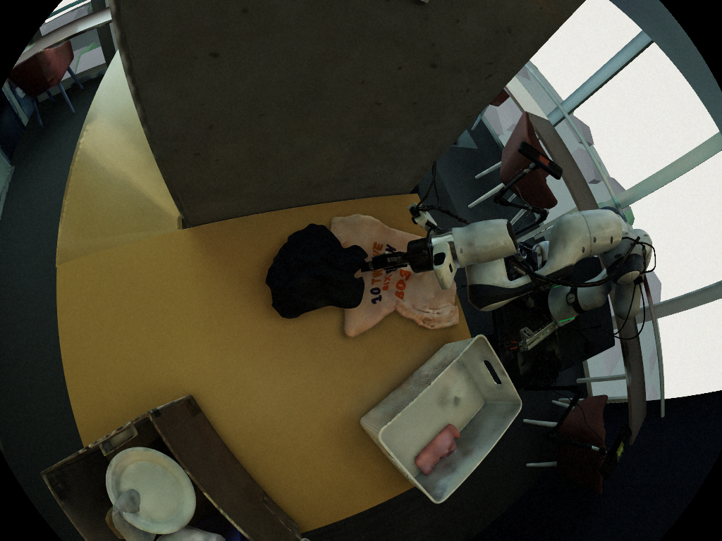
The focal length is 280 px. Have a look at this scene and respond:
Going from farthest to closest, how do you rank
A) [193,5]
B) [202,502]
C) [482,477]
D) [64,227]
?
1. [482,477]
2. [64,227]
3. [202,502]
4. [193,5]

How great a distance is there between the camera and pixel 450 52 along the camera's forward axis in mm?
377

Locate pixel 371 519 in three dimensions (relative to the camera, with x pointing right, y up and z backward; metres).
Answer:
(0.059, -1.449, -1.155)

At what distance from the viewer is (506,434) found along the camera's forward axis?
5.207 feet

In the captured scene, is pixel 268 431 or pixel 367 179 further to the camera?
pixel 367 179

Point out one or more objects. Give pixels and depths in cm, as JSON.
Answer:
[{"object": "black cable coil", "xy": [541, 367], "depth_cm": 88.4}, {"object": "dark cloth", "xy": [299, 283], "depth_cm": 60.0}, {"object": "pink cloth", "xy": [434, 454], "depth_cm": 65.3}, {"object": "white basket", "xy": [452, 392], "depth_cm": 75.5}, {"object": "white plate", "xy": [178, 499], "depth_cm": 30.3}]

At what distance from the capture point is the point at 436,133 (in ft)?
2.08

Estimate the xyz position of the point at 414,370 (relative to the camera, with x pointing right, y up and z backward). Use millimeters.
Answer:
(156, -290, -756)

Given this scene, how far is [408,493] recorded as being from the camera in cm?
127.1

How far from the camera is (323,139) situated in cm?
54.4

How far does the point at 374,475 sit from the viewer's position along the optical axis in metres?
0.62

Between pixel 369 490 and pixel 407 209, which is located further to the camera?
pixel 407 209

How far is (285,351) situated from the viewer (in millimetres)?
663

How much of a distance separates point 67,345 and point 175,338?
38.3 cm

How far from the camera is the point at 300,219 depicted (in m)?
0.78

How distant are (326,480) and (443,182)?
208.2cm

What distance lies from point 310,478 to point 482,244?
2.299 feet

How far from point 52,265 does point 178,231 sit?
4.736 feet
